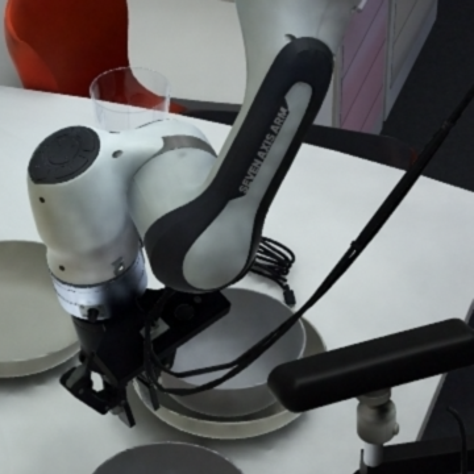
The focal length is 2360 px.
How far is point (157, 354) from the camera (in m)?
2.176
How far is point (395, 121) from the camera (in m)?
4.165
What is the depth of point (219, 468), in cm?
238.2
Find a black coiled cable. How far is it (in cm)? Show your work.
Pixel: (289, 298)
Edge pixels: (271, 280), (294, 254)
Size in the image = √((294 - 271)² + (280 - 254)²) = 35 px
Physical size ≈ 3.9 cm
Depth = focal length · physical size / size in the image = 2360 · 3.9 / 35 = 263.0 cm
